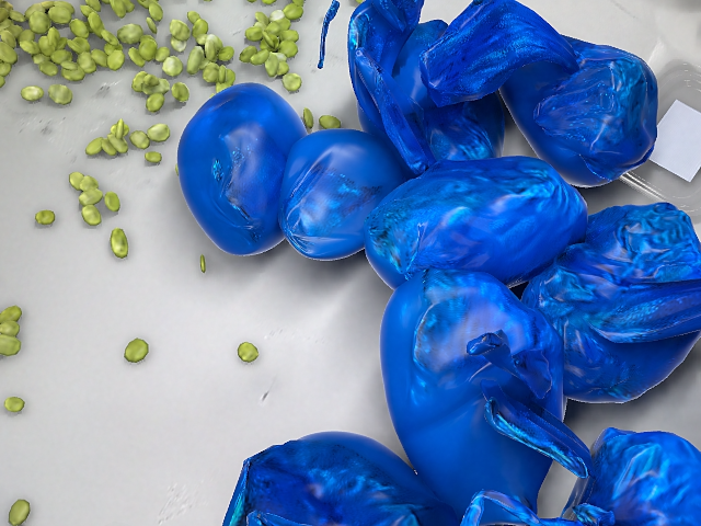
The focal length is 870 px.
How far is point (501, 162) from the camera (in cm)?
71.3
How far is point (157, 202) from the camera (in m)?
0.84
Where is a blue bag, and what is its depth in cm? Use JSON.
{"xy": [473, 342], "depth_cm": 51.3}
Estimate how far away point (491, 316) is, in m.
0.65
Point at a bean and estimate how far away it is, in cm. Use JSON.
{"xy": [138, 353], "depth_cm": 76.1}
